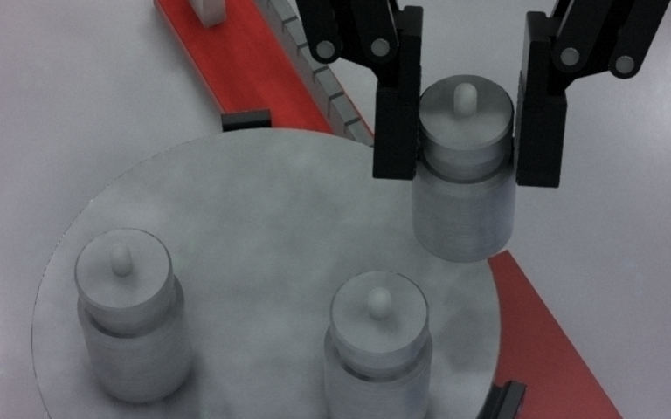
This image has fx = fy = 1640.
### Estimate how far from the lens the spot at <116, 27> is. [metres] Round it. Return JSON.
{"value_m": 0.55}

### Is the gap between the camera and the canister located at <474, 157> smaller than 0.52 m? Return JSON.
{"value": true}

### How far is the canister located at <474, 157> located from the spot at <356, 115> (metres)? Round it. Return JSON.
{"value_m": 0.15}

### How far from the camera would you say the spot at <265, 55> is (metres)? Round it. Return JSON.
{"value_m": 0.53}

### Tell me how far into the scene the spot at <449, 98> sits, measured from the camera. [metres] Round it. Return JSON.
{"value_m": 0.33}

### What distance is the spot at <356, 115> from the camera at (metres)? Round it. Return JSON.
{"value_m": 0.47}

